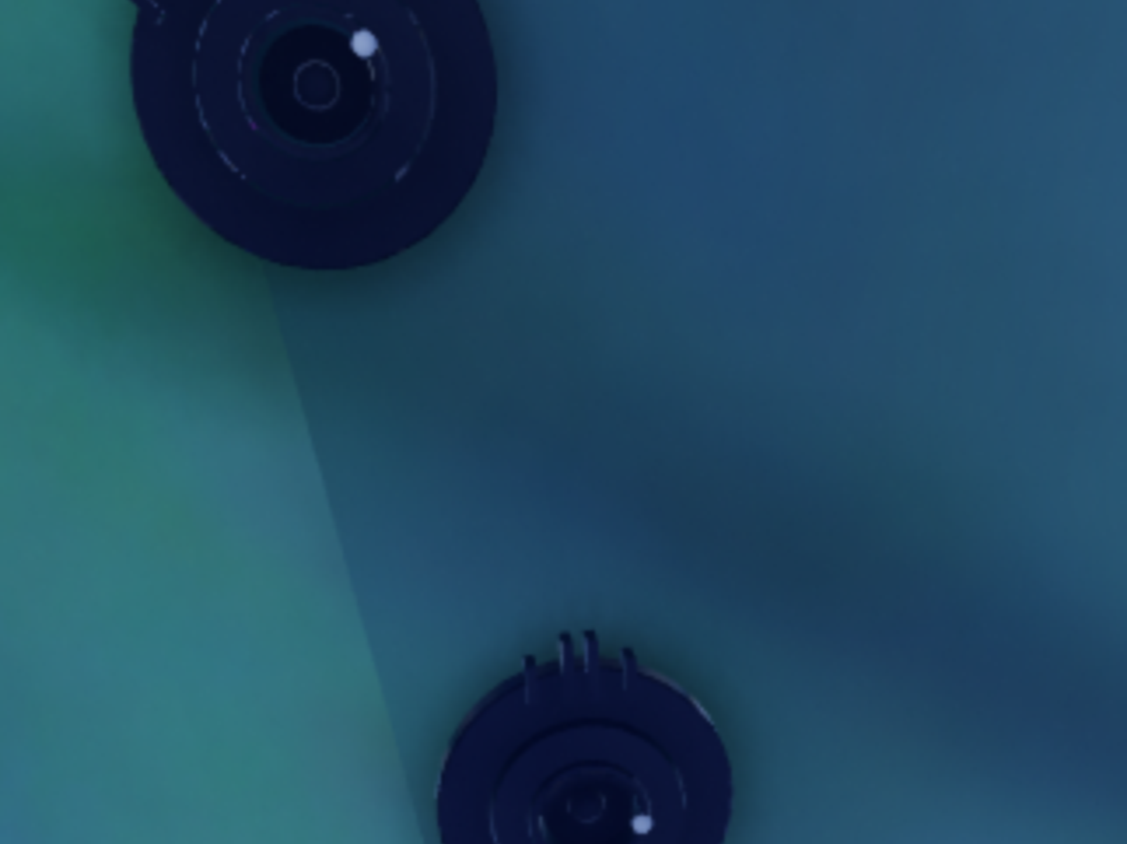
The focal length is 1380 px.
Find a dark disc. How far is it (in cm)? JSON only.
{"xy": [362, 47], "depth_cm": 20.1}
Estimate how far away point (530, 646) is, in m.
0.25
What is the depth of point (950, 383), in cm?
24.1
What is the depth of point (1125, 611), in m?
0.26
